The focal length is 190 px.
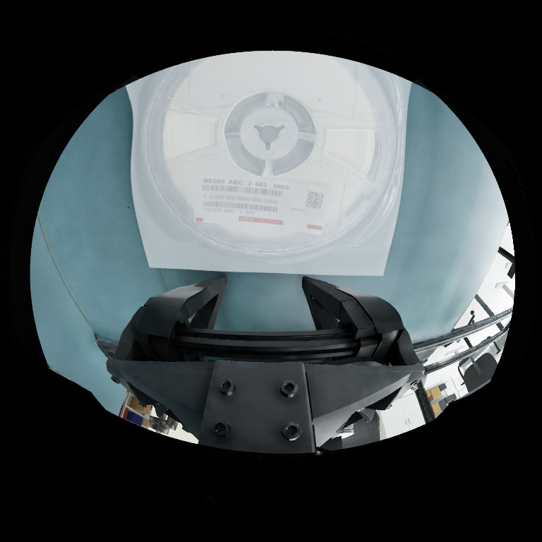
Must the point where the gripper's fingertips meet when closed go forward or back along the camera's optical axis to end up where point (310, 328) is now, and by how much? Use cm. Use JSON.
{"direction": "forward", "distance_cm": 5.3}

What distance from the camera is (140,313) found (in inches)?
3.14

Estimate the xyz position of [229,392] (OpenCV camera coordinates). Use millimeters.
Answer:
(-10, 30, 40)

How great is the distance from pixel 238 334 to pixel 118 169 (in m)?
0.166

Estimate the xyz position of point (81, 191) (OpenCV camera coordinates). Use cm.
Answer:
(-19.2, -8.0, 11.4)

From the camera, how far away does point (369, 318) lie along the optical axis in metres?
0.080

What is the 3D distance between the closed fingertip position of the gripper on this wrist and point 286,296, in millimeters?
36

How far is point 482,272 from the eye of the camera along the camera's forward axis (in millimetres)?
175

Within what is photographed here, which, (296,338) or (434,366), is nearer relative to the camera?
(296,338)

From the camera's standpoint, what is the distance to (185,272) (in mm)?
170

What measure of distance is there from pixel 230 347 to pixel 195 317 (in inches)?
2.58

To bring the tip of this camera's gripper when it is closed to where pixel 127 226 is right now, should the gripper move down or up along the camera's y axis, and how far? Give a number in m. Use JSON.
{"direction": "up", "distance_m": 0.048}

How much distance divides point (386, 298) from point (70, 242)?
0.390m

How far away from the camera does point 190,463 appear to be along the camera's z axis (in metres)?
0.023

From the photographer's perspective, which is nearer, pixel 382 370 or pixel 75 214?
pixel 382 370

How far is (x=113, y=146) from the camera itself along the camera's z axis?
9.8 centimetres

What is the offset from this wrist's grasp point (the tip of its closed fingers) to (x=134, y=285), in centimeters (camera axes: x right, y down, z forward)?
(-14.9, 0.9, 1.7)

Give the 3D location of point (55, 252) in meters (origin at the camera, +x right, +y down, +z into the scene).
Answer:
(-0.311, -0.027, 0.149)

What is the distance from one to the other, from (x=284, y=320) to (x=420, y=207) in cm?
18.2

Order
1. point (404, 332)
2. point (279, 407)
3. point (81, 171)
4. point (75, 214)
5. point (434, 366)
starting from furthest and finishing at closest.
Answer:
1. point (434, 366)
2. point (75, 214)
3. point (81, 171)
4. point (404, 332)
5. point (279, 407)

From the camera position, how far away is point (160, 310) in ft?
0.267

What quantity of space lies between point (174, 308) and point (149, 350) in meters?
0.026

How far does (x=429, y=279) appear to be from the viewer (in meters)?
0.178

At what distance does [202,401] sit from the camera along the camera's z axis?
43 millimetres

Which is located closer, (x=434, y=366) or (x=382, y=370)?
(x=382, y=370)

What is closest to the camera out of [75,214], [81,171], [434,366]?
[81,171]

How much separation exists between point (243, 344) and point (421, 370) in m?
0.083
